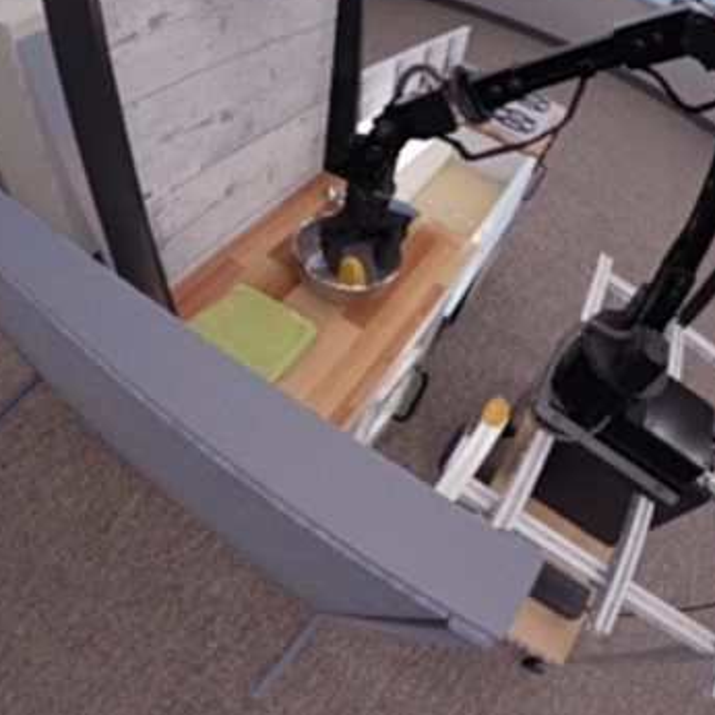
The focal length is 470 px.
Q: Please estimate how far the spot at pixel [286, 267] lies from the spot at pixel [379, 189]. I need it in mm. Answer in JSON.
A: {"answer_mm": 173}
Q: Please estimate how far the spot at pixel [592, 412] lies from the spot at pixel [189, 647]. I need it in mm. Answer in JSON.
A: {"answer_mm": 758}
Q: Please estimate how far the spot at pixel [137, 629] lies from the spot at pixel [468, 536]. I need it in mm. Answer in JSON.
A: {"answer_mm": 836}
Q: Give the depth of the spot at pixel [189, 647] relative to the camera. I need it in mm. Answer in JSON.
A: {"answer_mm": 711}
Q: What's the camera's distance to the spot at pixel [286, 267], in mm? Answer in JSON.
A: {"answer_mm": 528}
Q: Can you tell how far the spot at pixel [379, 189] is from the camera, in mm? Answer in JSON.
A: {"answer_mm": 395}
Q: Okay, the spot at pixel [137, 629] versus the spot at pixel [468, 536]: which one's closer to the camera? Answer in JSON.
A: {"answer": "spot at pixel [468, 536]"}
